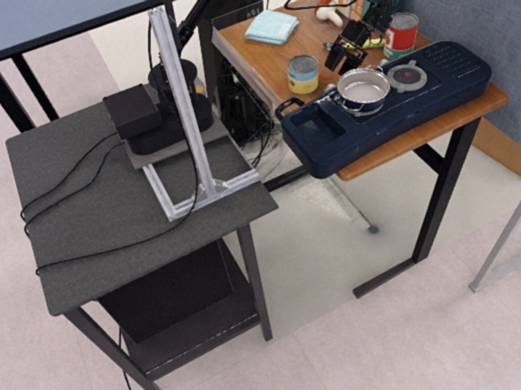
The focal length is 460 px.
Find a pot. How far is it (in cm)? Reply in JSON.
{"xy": [368, 84], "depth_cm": 91.5}
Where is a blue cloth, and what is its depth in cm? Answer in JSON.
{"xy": [269, 33], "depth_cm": 112.5}
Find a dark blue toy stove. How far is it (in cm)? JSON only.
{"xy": [316, 140], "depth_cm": 89.8}
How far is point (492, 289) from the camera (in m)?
1.41
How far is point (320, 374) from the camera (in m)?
1.31
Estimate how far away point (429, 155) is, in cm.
115.9
